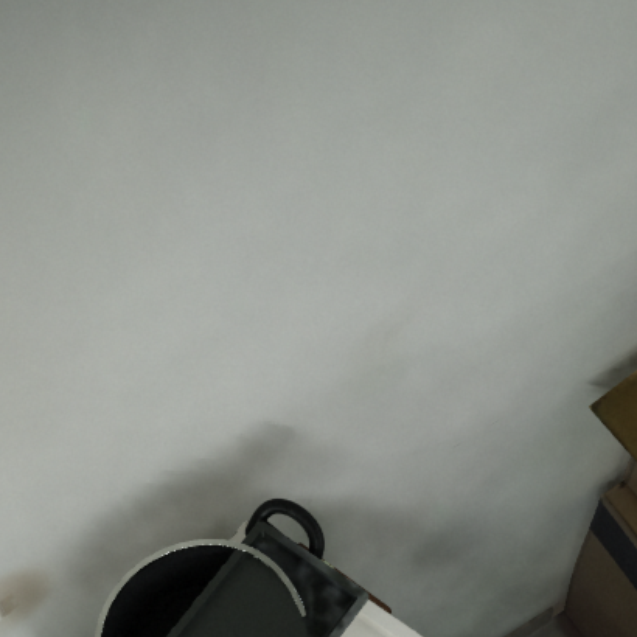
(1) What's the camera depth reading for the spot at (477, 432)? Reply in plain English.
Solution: I'd estimate 2.41 m.
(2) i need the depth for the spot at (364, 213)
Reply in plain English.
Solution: I'd say 1.68 m.
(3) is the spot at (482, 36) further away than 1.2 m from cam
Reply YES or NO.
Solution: YES.
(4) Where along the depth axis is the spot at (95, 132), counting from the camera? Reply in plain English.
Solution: The spot at (95, 132) sits about 1.32 m away.
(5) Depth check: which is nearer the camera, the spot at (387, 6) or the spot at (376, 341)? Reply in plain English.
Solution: It looks like the spot at (387, 6) is nearer.
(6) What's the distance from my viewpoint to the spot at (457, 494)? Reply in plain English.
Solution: About 2.58 m from the camera.
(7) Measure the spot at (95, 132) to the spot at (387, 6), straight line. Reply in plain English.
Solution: Around 0.28 m, point to point.
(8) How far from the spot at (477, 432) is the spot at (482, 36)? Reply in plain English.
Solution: 0.97 m or so.
